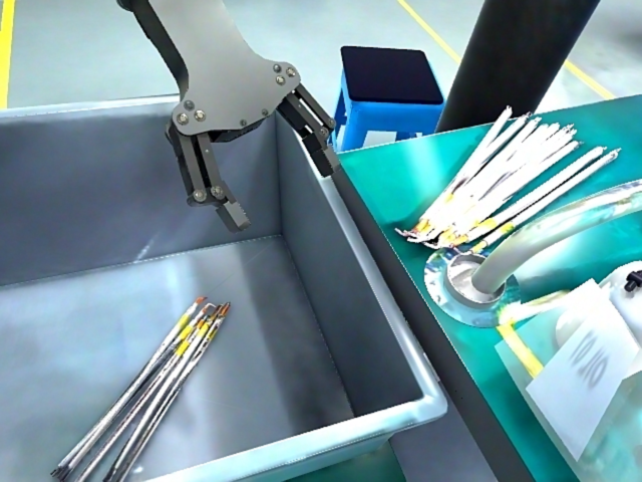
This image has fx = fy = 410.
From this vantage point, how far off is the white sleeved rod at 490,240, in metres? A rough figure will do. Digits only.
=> 0.36
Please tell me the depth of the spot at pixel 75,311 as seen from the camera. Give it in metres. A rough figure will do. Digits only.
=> 0.56
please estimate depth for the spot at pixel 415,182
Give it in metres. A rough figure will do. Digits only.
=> 0.41
